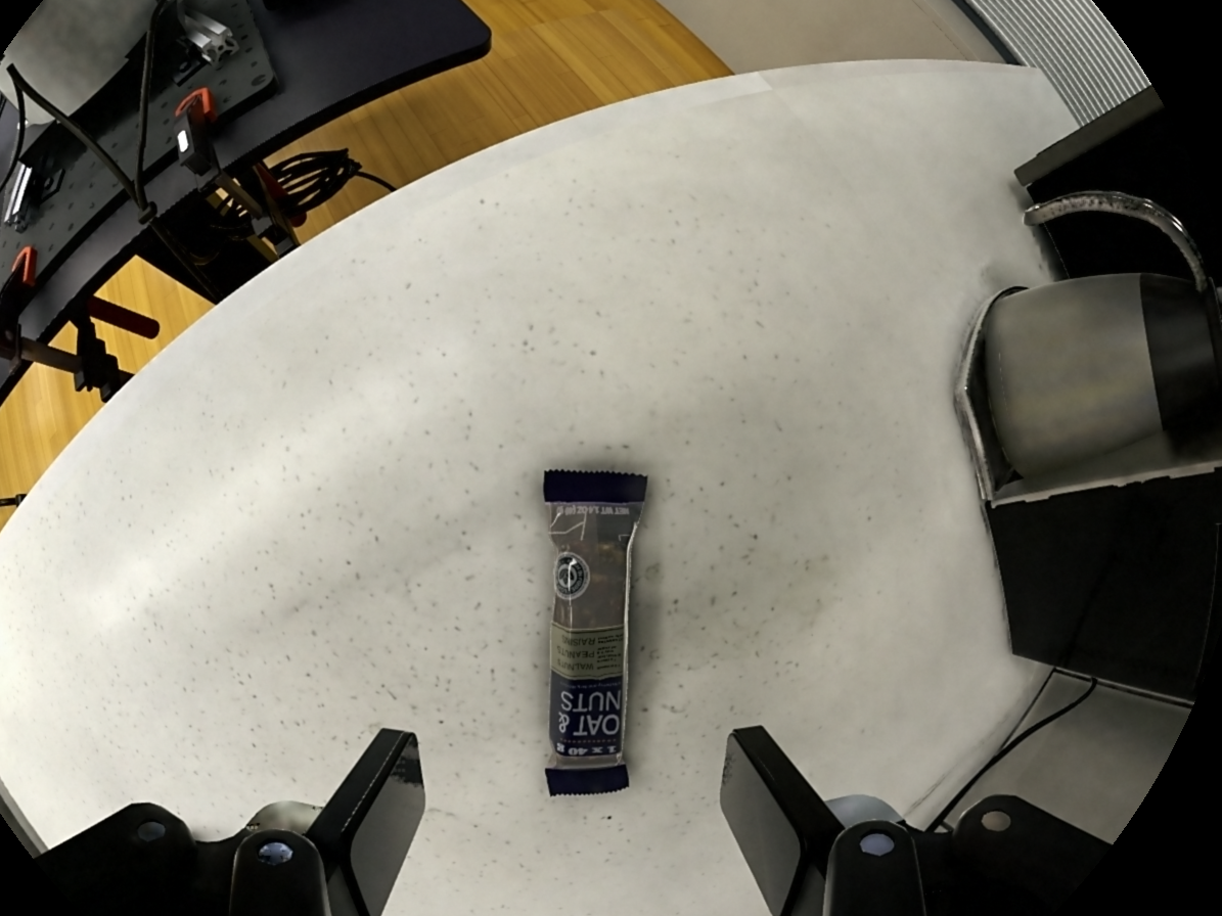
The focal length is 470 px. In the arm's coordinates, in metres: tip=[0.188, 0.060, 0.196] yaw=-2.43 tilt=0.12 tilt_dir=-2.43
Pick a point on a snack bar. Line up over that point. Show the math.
Snack bar: pixel (595, 545)
Where the gripper would land: (538, 610)
Offset right in the picture ≈ 0.023 m
Offset up in the picture ≈ 0.033 m
Picture right, in the arm's axes = (cos(yaw), sin(yaw)) = (cos(-2.43), sin(-2.43)) = (-0.757, -0.653)
Picture up, in the arm's axes = (-sin(yaw), cos(yaw)) = (0.653, -0.757)
Move = offset right * picture right + offset up * picture up = 0.023 * (-0.757, -0.653) + 0.033 * (0.653, -0.757) = (0.004, -0.040) m
New position = tip + move = (0.188, 0.060) + (0.004, -0.040) = (0.192, 0.020) m
Distance to move = sqrt(0.004^2 + (-0.040)^2) = 0.040 m
Lined up to begin with (within 0.02 m)? 0.040 >= 0.02, so no
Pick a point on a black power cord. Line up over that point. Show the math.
Black power cord: pixel (948, 808)
Where the gripper would land: (538, 610)
Offset right in the picture ≈ 0.295 m
Offset up in the picture ≈ -0.200 m
Picture right, in the arm's axes = (cos(yaw), sin(yaw)) = (cos(-2.43), sin(-2.43)) = (-0.757, -0.653)
Picture up, in the arm's axes = (-sin(yaw), cos(yaw)) = (0.653, -0.757)
Move = offset right * picture right + offset up * picture up = 0.295 * (-0.757, -0.653) + (-0.200) * (0.653, -0.757) = (-0.354, -0.041) m
New position = tip + move = (0.188, 0.060) + (-0.354, -0.041) = (-0.166, 0.019) m
Distance to move = sqrt((-0.354)^2 + (-0.041)^2) = 0.356 m
Lined up to begin with (within 0.02 m)? 0.356 >= 0.02, so no
